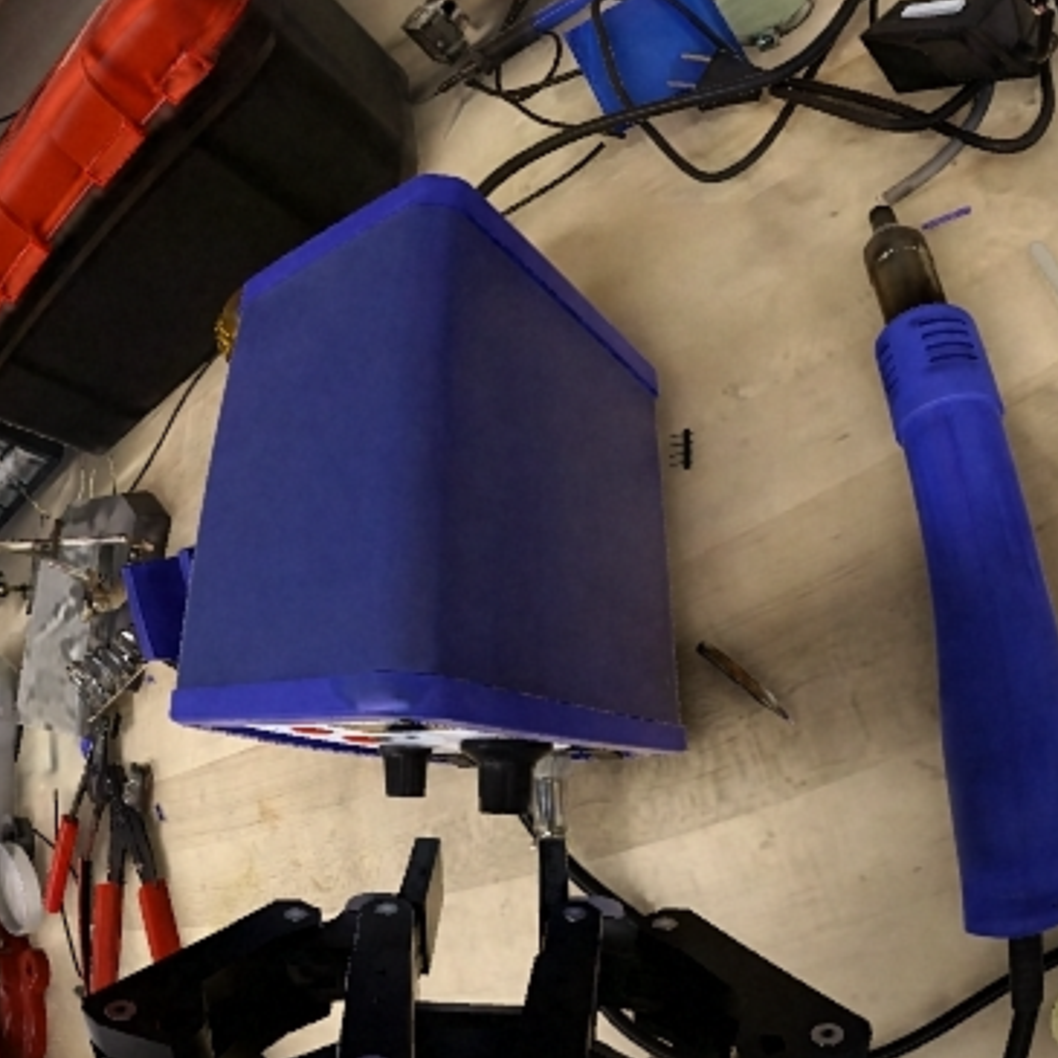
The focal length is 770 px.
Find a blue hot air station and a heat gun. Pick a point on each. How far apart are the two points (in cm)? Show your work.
Blue hot air station: pixel (436, 439), depth ~ 17.7 cm
Heat gun: pixel (1004, 815), depth ~ 13.8 cm
Gap in the image plane ~ 15.4 cm
Depth gap = 17.7 - 13.8 = 3.9 cm
Total distance = sqrt(gap in the image plane**2 + depth gap**2) = sqrt(15.4**2 + 3.9**2) = 15.9 cm
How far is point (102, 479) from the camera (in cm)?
60.4
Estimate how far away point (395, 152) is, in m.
0.463
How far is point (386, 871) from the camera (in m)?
0.293
